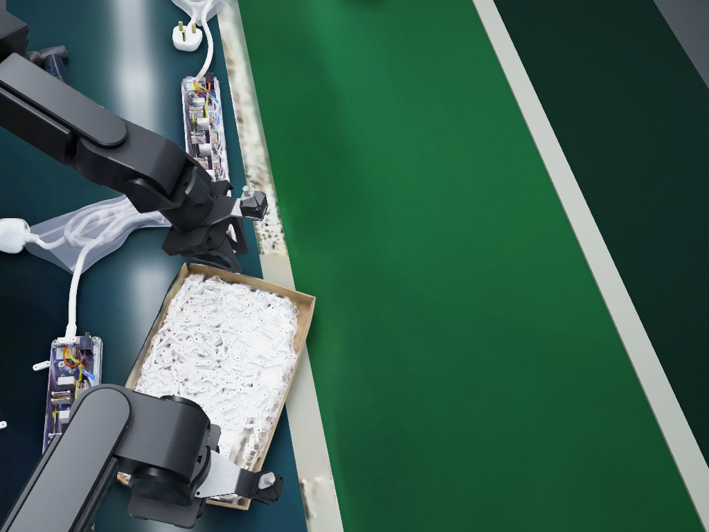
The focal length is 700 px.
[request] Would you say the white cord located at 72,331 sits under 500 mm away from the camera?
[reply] No.
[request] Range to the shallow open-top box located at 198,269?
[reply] 958 mm.
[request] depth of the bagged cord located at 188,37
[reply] 1199 mm.
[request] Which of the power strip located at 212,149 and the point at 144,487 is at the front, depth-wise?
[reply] The point at 144,487.
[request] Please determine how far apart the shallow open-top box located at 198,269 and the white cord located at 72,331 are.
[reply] 179 mm.
